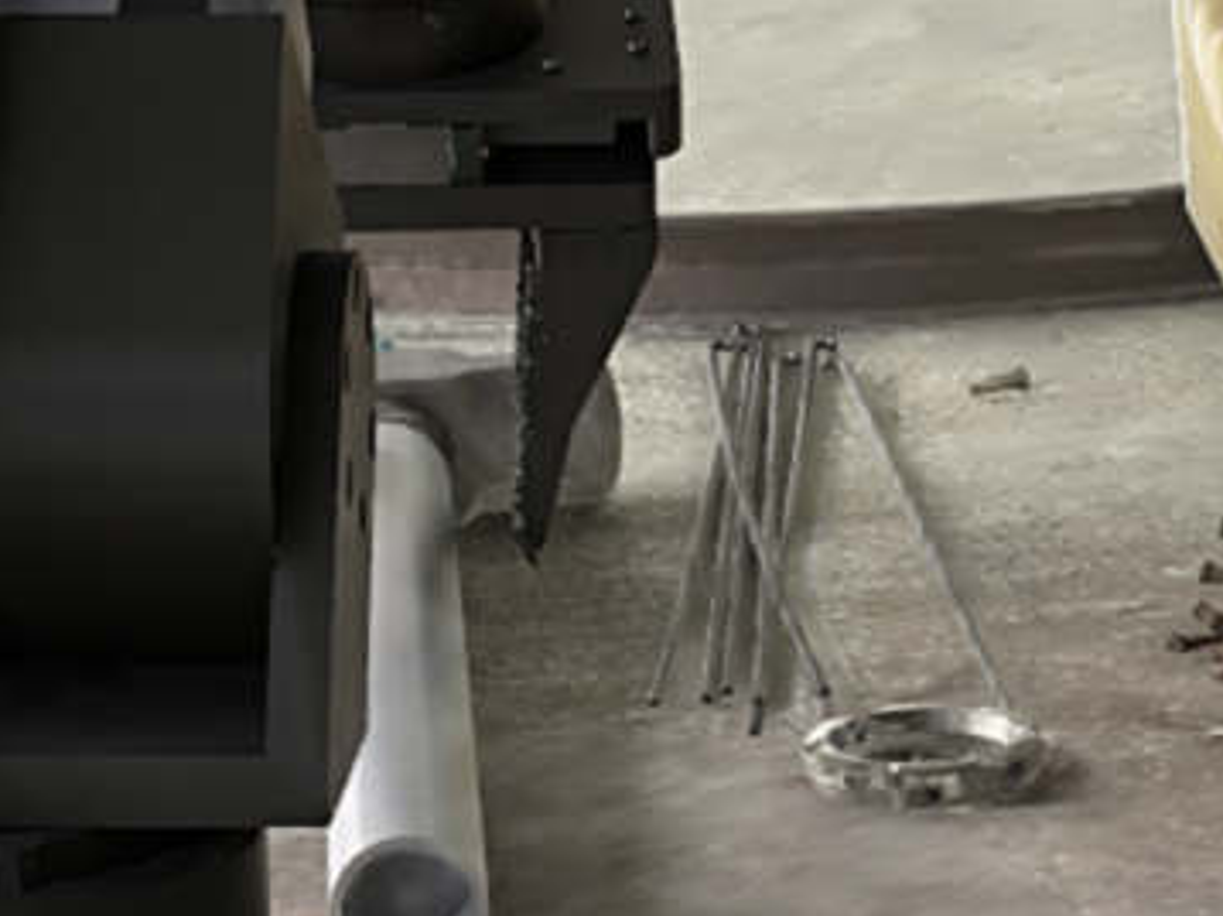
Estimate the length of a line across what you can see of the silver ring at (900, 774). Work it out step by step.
True size ≈ 3.9 cm
Opposite edges: (802, 757), (1047, 757)
Size in pixels = 1047 − 802 = 245 px
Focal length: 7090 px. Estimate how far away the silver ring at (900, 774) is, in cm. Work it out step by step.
Depth = focal length × true size / size in pixels = 7090 × 3.9 / 245 = 112.9 cm
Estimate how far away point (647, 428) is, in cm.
139.0
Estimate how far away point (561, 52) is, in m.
1.215
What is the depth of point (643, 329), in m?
1.468
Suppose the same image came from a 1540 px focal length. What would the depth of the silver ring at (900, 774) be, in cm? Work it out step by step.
Depth = focal length × true size / size in pixels = 1540 × 3.9 / 245 = 24.5 cm
